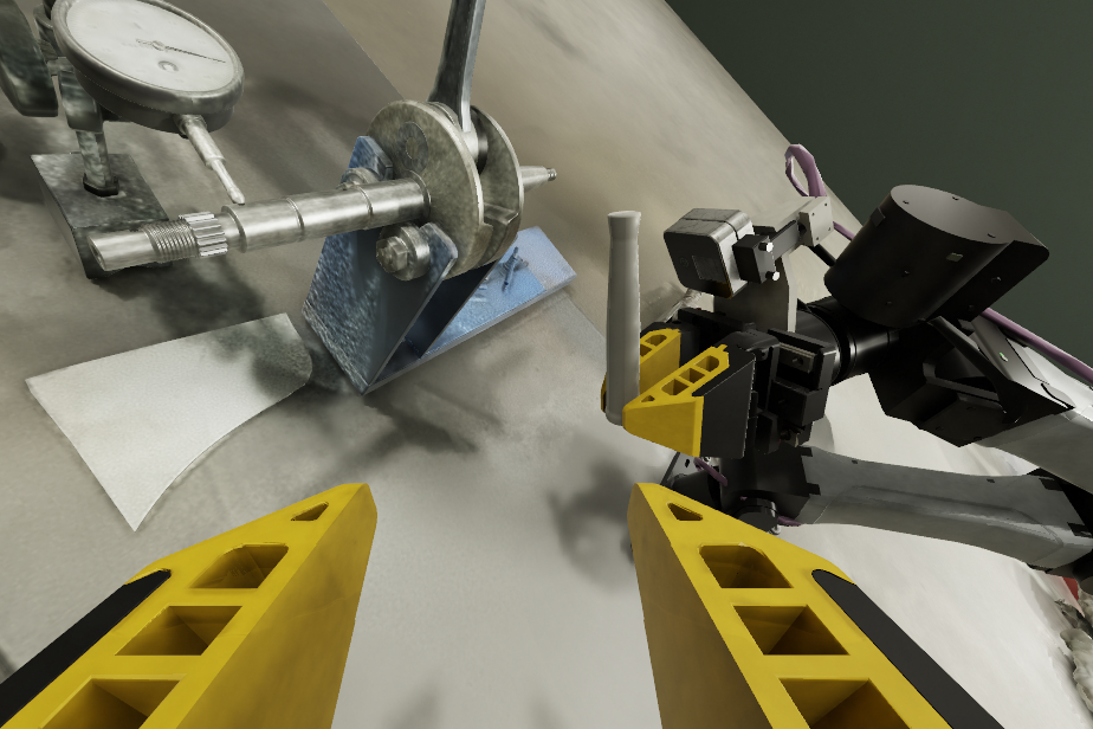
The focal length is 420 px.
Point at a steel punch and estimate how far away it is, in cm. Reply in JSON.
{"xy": [621, 245], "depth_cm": 19.1}
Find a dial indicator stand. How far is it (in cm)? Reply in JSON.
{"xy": [133, 52], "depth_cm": 16.7}
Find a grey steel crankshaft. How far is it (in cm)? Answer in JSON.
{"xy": [445, 185], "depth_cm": 21.6}
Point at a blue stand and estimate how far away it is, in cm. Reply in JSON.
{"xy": [372, 307], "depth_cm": 29.2}
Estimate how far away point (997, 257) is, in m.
0.212
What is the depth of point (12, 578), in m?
0.218
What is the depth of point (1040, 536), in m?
0.336
